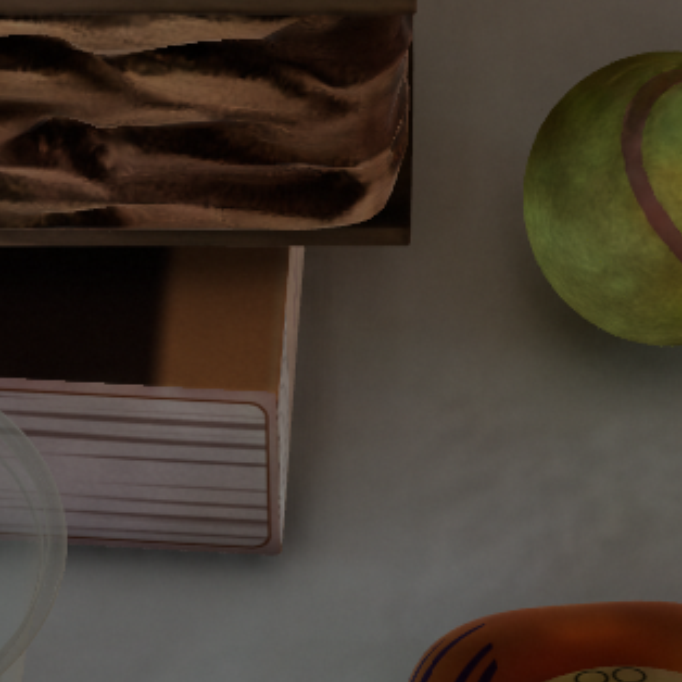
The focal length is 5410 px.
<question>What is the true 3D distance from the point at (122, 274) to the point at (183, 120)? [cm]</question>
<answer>Approximately 6 centimetres.</answer>
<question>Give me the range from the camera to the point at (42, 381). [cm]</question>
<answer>Approximately 110 centimetres.</answer>
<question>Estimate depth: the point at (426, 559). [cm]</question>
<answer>Approximately 114 centimetres.</answer>
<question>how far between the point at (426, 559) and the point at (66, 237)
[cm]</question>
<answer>Approximately 10 centimetres.</answer>
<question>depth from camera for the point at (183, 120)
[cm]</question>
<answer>Approximately 108 centimetres.</answer>
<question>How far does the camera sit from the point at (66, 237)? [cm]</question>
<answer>Approximately 111 centimetres.</answer>
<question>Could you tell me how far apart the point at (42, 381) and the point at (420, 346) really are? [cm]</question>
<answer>Approximately 11 centimetres.</answer>
